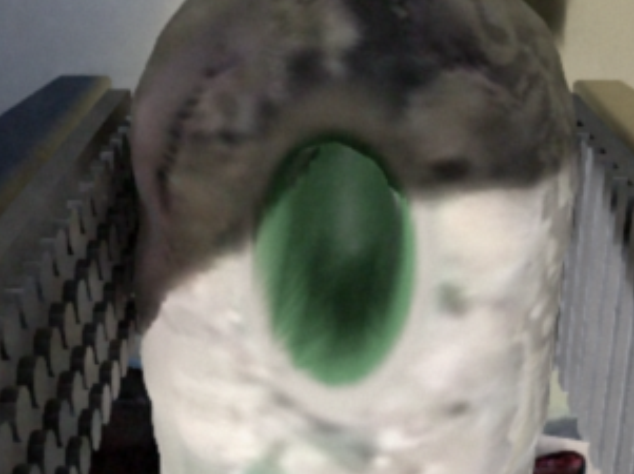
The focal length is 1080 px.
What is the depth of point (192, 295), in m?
0.09
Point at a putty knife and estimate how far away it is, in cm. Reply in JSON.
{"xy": [317, 226], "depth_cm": 9.1}
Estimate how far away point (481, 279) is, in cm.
8.3
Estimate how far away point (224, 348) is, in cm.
8.8
